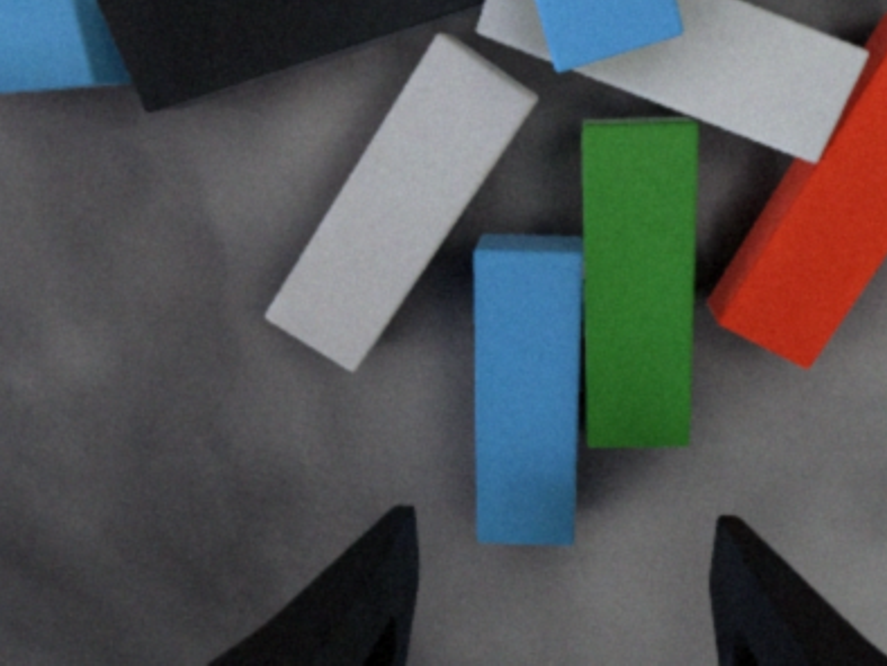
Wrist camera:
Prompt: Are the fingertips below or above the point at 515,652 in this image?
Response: above

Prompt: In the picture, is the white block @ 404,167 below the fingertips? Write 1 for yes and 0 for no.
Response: 0

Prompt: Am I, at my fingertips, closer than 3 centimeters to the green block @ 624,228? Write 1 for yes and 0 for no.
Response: 0

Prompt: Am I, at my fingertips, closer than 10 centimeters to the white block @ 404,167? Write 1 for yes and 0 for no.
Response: 1

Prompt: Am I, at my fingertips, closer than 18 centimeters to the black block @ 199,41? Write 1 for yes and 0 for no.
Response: 1

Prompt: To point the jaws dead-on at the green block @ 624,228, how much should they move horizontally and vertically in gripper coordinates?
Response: right by 0.8 centimeters and up by 4.4 centimeters

